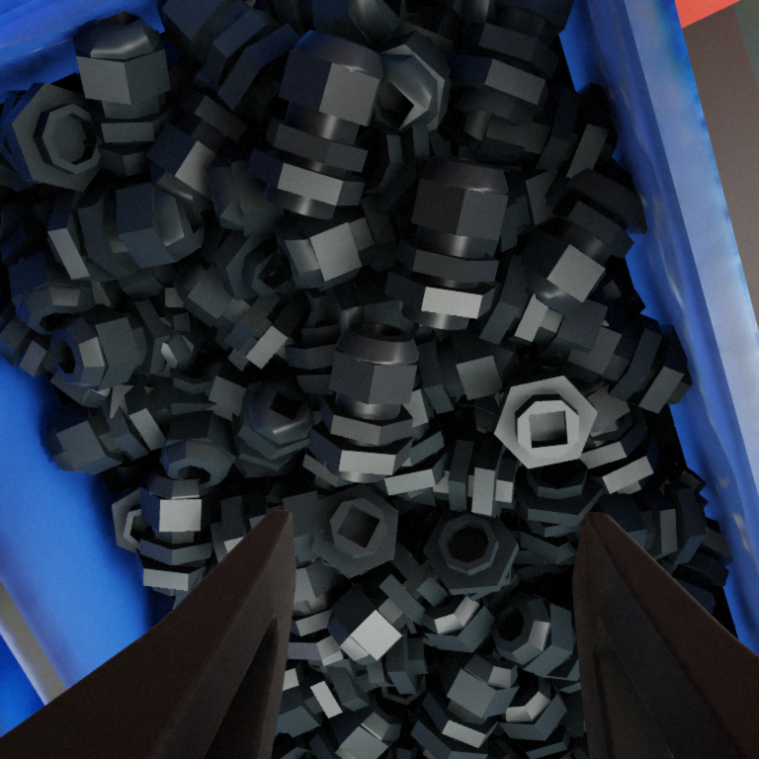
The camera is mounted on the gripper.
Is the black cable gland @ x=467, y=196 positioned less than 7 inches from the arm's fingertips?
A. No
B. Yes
B
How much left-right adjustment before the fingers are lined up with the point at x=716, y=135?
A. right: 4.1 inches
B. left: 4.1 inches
A
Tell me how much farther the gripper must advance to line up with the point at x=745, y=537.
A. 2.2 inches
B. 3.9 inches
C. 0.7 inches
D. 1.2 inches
A
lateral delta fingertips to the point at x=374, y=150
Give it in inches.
Left: 0.6 inches
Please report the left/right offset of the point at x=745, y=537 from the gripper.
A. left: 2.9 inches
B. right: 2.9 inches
B
